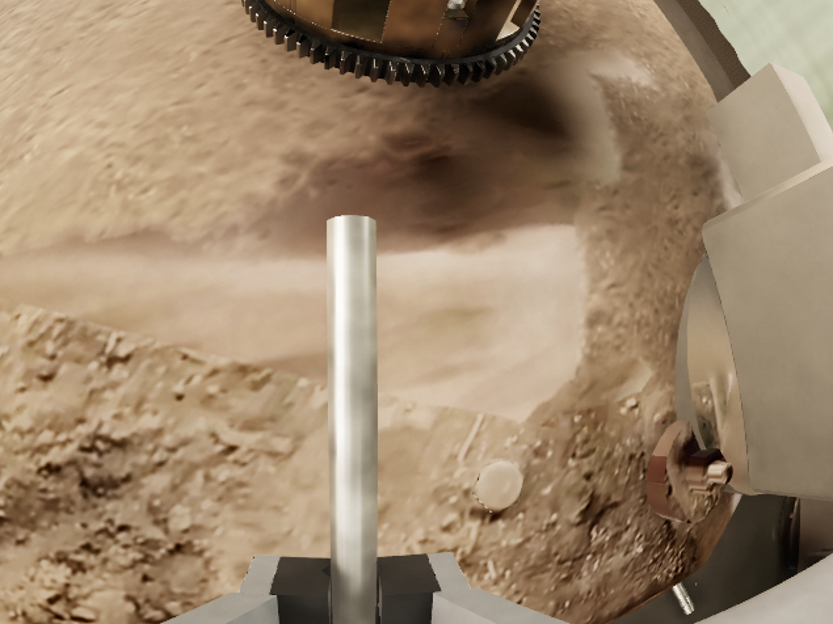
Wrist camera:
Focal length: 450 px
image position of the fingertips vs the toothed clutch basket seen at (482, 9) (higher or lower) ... lower
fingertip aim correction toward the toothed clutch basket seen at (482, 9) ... 3.7 cm right and 14.3 cm up
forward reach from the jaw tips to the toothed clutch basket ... 1.8 cm
